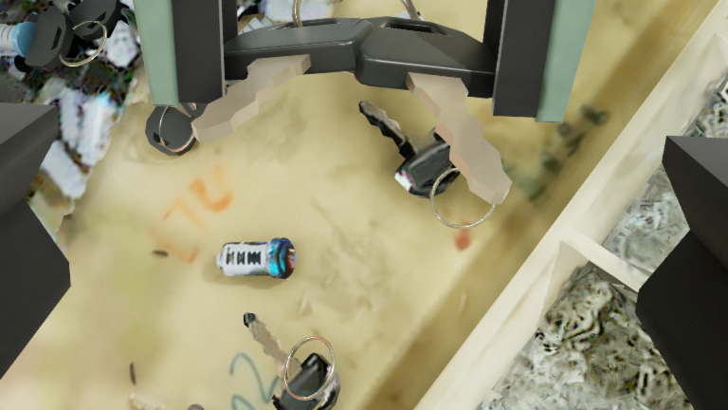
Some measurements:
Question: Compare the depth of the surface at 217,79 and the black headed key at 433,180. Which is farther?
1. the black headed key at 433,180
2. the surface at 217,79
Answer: 1. the black headed key at 433,180

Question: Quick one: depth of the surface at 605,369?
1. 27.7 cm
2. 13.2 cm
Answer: 1. 27.7 cm

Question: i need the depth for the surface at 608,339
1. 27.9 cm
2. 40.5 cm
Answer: 1. 27.9 cm

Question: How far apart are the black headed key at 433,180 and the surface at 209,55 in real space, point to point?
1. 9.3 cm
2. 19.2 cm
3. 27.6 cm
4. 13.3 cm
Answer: 2. 19.2 cm

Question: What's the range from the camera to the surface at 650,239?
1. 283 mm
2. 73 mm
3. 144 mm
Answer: 1. 283 mm

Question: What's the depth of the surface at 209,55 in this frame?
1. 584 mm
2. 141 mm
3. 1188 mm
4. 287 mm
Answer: 2. 141 mm

